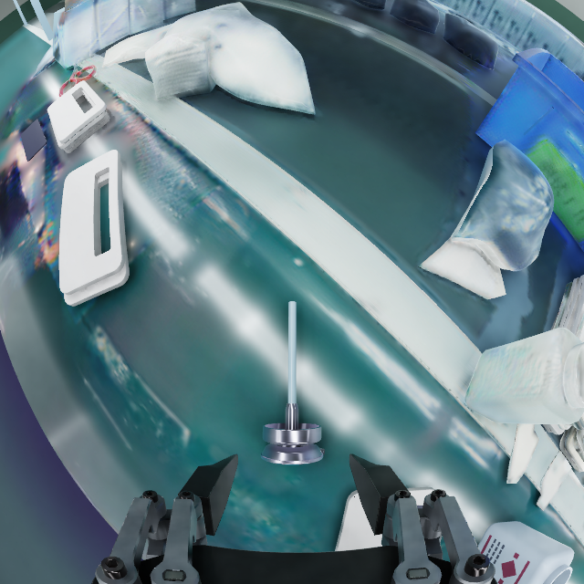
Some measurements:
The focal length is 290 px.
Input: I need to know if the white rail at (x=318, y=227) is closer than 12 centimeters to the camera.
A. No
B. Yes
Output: A.
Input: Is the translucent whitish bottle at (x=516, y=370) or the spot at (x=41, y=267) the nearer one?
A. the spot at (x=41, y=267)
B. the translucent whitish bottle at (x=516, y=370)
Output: B.
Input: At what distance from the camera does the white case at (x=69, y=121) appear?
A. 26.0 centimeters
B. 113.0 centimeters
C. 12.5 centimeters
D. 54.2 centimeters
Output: A.
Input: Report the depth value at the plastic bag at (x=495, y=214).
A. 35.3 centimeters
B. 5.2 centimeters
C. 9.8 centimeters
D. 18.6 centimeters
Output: D.
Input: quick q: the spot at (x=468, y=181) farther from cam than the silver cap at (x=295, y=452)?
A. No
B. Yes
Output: B.
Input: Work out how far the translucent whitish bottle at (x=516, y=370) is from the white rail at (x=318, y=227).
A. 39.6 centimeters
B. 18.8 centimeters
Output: B.
